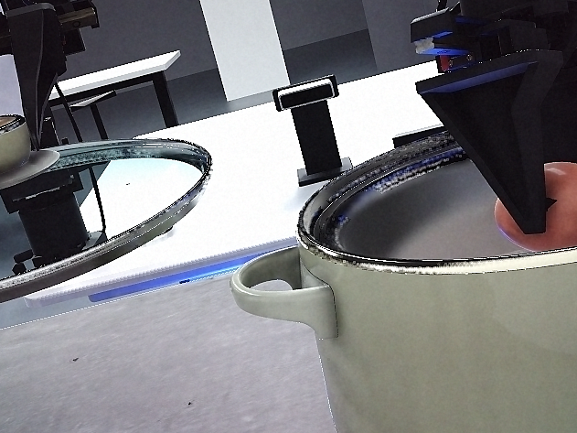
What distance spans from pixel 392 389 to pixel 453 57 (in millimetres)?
142

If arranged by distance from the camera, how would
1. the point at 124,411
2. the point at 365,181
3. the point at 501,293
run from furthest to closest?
the point at 124,411 → the point at 365,181 → the point at 501,293

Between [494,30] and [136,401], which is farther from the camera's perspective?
[136,401]

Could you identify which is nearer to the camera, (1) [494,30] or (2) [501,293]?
(2) [501,293]

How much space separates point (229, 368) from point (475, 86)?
0.293 meters

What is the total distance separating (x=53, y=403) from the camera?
24.54 inches

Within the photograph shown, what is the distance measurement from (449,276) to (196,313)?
43.9cm

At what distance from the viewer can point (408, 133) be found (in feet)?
3.417

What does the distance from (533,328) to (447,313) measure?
0.031 meters

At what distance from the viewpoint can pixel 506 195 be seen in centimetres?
39.4

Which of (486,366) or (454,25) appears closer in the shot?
(486,366)

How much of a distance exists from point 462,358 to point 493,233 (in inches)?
8.17

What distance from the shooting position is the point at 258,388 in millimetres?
564

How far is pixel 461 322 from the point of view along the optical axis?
12.37 inches

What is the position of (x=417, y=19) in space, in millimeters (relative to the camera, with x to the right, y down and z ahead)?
(52, -80, 355)

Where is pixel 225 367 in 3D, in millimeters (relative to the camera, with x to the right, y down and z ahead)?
(-44, 105, 608)

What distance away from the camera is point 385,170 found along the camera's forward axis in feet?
1.624

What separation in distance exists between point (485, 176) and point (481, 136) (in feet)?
0.060

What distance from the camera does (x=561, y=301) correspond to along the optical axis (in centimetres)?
29.7

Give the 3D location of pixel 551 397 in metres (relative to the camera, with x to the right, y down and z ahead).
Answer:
(0.092, 0.064, 0.307)

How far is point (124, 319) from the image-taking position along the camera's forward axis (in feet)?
2.482

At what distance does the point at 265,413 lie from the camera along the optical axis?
52.9 centimetres

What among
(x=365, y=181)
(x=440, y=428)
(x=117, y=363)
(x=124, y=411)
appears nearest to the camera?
(x=440, y=428)
